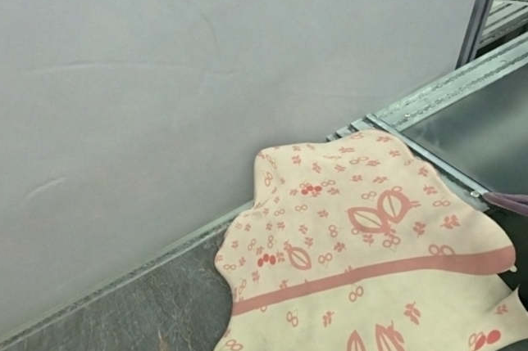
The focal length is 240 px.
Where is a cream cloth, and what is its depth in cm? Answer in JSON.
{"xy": [370, 276], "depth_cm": 24.4}
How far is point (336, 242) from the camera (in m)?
0.28
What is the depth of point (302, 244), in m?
0.29
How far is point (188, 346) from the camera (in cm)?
27.6
